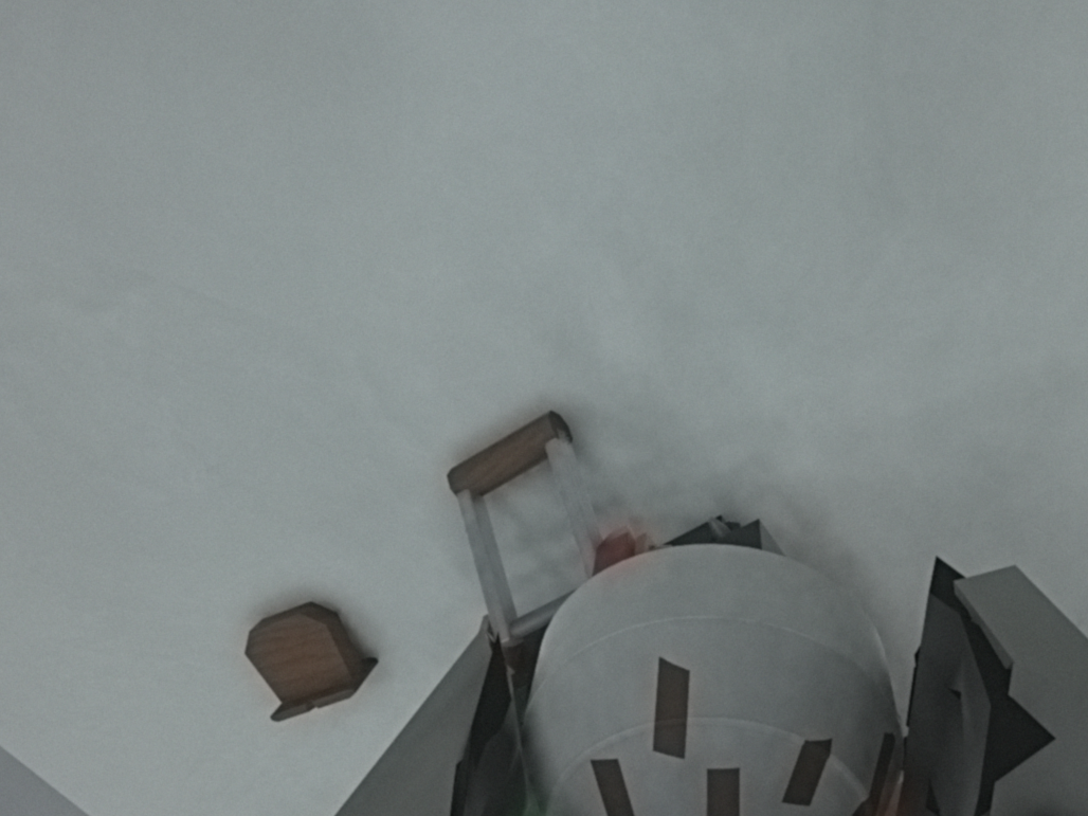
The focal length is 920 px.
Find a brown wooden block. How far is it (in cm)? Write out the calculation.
Position in the image: (307, 639)
Endpoints: (293, 607), (329, 705)
Size in the image = √((329 − 293)² + (705 − 607)²) = 104 px
Real size ≈ 4.0 cm
Depth = focal length × real size ÷ size in the image = 920 × 4.0 ÷ 104 = 35.4 cm
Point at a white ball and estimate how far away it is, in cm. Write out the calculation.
Position in the image: (652, 725)
Endpoints: (528, 777), (894, 698)
Size in the image = √((894 − 528)² + (777 − 698)²) = 374 px
Real size ≈ 4.4 cm
Depth = focal length × real size ÷ size in the image = 920 × 4.4 ÷ 374 = 10.8 cm
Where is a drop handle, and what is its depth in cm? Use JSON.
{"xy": [556, 445], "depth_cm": 30.2}
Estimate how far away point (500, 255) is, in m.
0.286
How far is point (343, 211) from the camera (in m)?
0.280
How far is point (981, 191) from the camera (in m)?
0.270
